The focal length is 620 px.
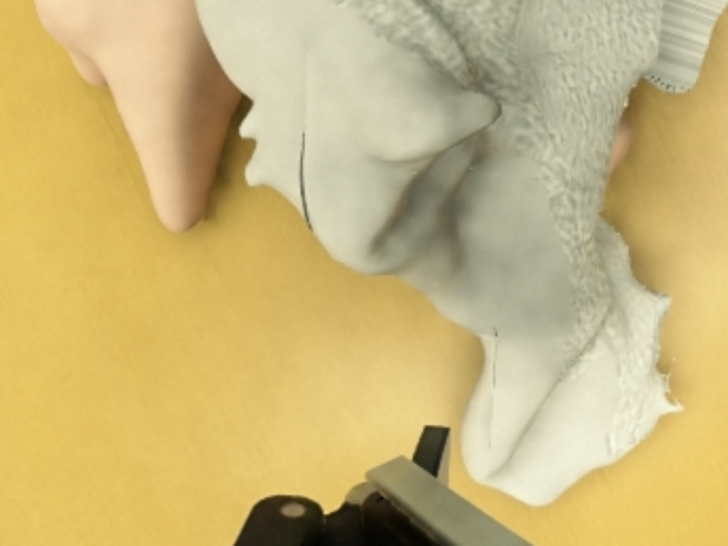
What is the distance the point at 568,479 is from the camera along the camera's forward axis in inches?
9.62

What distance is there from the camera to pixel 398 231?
0.166 meters

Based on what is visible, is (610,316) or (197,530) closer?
(610,316)

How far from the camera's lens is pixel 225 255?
28.6cm

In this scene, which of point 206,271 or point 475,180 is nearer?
point 475,180

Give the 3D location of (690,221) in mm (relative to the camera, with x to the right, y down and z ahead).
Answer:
(136, -24, 233)

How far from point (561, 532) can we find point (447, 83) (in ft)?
0.750

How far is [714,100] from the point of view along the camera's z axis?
0.727ft

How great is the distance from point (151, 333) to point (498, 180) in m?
0.205

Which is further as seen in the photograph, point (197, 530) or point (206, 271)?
point (197, 530)

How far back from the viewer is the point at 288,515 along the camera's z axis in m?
0.108

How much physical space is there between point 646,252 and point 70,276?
11.27 inches

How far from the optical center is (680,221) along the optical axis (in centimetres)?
23.4

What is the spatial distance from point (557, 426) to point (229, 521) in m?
0.188

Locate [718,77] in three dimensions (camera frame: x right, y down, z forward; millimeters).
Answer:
(144, -86, 219)

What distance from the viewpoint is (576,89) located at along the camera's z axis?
0.163 meters

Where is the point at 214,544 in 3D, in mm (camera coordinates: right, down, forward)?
(-90, 150, 321)

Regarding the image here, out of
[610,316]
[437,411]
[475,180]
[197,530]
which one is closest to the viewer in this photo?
[475,180]

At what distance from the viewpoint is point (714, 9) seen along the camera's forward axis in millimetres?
180

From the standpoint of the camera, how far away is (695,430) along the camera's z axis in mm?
247

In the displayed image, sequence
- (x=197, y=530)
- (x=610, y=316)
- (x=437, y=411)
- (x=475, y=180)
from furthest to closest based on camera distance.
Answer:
(x=197, y=530) → (x=437, y=411) → (x=610, y=316) → (x=475, y=180)

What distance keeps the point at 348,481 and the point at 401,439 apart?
3.7cm

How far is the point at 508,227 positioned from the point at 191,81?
0.131 meters
